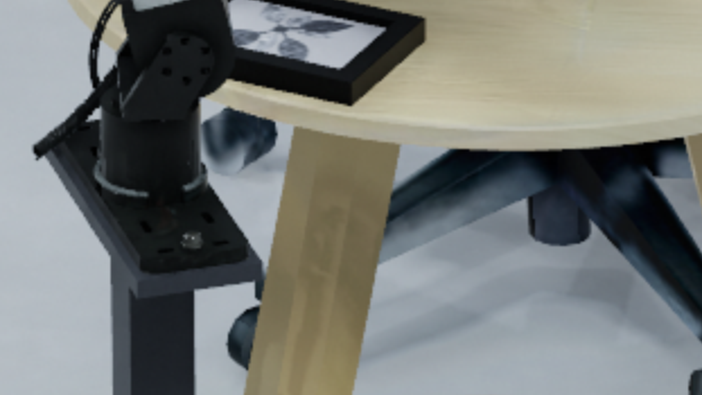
Pixel x=441, y=217 sits 17.9 feet from the camera.
The vector from pixel x=132, y=73 to pixel x=170, y=199 has a length of 0.3 feet.
Pixel x=132, y=73 is at a depth of 13.2 feet.
